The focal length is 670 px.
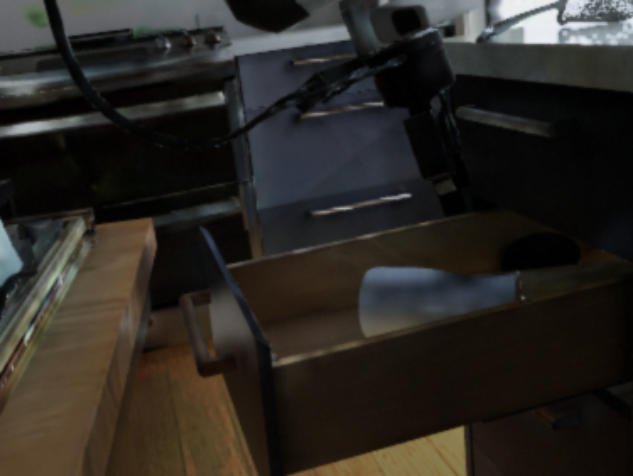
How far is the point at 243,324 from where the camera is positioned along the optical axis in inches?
22.59

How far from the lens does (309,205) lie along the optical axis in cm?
207.9

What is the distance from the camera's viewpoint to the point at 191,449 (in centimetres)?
161.3

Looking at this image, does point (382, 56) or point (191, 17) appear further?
point (191, 17)

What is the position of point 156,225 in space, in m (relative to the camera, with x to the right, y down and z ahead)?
(-0.440, -0.035, 1.806)

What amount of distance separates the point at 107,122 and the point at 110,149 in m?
0.100

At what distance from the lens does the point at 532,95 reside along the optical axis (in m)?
0.694

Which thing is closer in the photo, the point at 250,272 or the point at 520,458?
the point at 250,272

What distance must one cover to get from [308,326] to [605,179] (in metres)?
0.368

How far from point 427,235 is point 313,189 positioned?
1.228 meters

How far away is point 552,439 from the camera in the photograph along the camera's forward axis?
80.2 centimetres

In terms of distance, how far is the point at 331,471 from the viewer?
1494 mm

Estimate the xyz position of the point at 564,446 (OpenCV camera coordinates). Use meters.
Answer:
(0.276, 0.232, 0.781)

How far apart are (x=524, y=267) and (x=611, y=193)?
0.898 ft

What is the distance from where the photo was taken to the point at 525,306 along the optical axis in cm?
61.6

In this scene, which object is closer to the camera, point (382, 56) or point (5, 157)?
point (382, 56)

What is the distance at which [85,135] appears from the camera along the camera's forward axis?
5.688 feet
